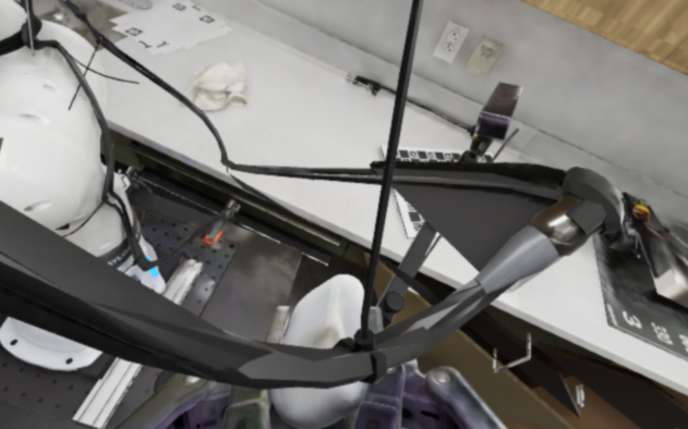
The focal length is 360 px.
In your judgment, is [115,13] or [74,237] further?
[115,13]

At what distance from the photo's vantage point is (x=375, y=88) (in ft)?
3.837

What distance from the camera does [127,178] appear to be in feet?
2.415

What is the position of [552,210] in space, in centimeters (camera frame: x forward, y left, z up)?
(10.2, -6.1, 0.2)

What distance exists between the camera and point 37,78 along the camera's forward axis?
1.079 ft

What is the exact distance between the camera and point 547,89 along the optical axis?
1.047 m

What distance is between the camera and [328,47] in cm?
118.1

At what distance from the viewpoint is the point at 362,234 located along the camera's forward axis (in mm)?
846

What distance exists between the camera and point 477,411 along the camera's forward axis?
116 millimetres

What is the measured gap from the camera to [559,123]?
3.640ft

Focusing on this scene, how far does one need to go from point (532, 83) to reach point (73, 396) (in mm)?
1282

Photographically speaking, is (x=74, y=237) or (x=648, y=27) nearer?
(x=74, y=237)

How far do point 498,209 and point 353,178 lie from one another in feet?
0.346

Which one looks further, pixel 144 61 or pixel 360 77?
pixel 360 77

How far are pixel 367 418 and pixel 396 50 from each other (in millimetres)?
1189

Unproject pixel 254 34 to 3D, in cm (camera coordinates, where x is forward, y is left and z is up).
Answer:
(122.2, 30.9, 64.1)

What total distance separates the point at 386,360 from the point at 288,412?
2.63 inches
